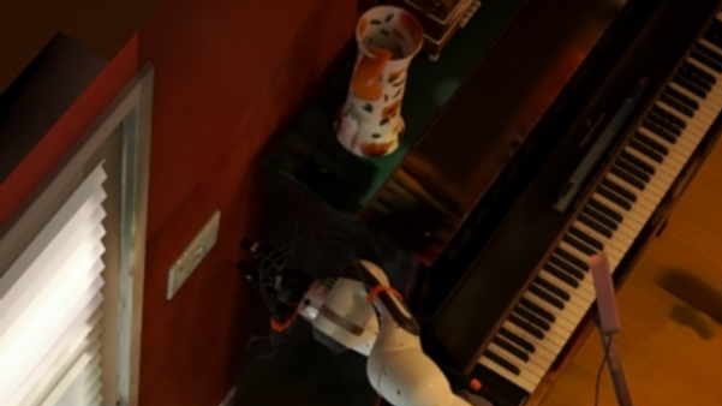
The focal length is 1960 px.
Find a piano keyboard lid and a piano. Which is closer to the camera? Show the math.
Piano keyboard lid: at (521, 234), depth ~ 444.5 cm
Piano: at (434, 207), depth ~ 393.1 cm
Comparison: 393.1 < 444.5
Closer: piano
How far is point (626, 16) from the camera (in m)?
4.686
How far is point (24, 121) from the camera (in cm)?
296.2
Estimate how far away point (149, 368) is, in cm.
413.7
